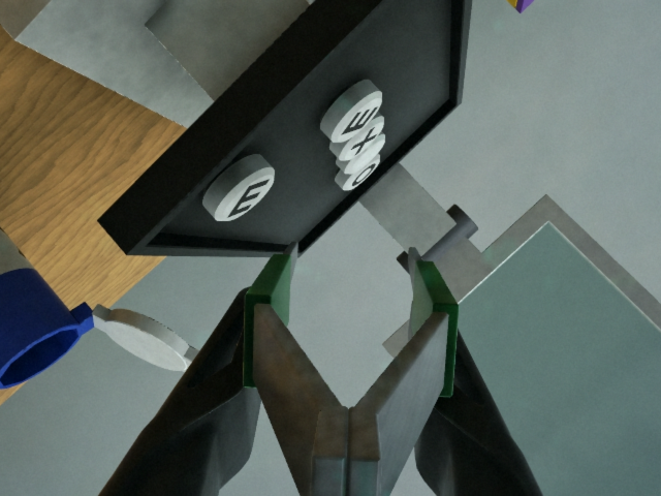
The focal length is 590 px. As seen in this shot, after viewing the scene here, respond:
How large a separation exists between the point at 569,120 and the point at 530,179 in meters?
0.087

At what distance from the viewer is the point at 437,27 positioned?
14.4 cm

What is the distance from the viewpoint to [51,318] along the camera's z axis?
159mm

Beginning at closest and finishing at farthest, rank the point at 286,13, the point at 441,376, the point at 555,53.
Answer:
1. the point at 441,376
2. the point at 286,13
3. the point at 555,53

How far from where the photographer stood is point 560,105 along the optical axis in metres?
0.682

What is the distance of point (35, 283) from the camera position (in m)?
0.164

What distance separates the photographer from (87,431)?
632mm

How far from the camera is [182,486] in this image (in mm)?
65

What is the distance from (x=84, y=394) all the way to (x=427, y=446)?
0.636m

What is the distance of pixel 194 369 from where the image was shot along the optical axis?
0.080 m

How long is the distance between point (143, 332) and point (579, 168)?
0.618 meters

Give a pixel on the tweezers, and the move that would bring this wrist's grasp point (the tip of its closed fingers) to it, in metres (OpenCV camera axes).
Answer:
(279,366), offset (-0.008, 0.003, -0.045)

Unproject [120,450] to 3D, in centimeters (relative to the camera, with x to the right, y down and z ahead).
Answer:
(-21.9, 21.1, 62.7)

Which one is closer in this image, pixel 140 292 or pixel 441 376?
pixel 441 376

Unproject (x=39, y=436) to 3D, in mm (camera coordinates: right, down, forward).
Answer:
(-304, 197, 632)

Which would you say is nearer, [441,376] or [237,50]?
[441,376]

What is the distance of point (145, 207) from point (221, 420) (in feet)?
0.157

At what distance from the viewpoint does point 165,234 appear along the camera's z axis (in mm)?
123
